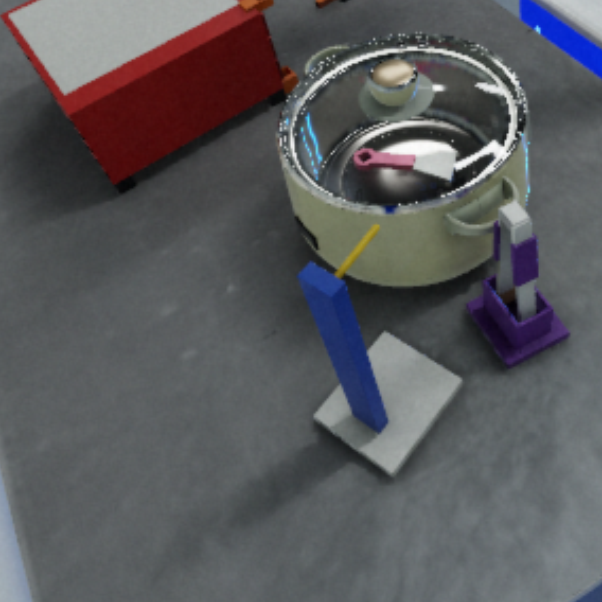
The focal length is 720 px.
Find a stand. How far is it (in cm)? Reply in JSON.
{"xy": [380, 403], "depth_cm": 59.8}
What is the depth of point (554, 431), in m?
0.621
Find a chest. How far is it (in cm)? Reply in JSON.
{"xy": [151, 39], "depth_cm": 82.5}
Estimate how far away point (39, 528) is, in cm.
63.1
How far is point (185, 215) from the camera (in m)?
0.834
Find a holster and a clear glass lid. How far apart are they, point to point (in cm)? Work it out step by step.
Holster: at (501, 327), depth ≈ 67.0 cm
Clear glass lid: at (372, 109), depth ≈ 65.6 cm
Difference in the image plane ≈ 23.3 cm
Depth difference = 67.0 - 65.6 = 1.4 cm
Straight-line distance = √(difference in the image plane² + depth difference²) = √(23.3² + 1.4²) = 23.3 cm
